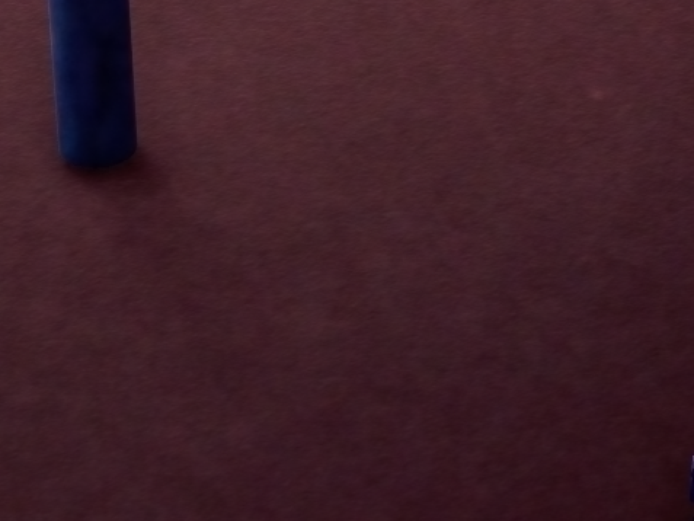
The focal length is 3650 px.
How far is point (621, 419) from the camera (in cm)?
63.1
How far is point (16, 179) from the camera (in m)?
0.70
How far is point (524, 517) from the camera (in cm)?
61.1
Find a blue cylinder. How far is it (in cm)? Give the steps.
Position in the image: (88, 73)
Endpoints: (51, 44), (130, 39)
Apparent span = sqrt((130 - 51)^2 + (44 - 39)^2) = 79 px
Physical span ≈ 1.5 cm
Depth = focal length * physical span / apparent span = 3650 * 1.5 / 79 = 69.3 cm
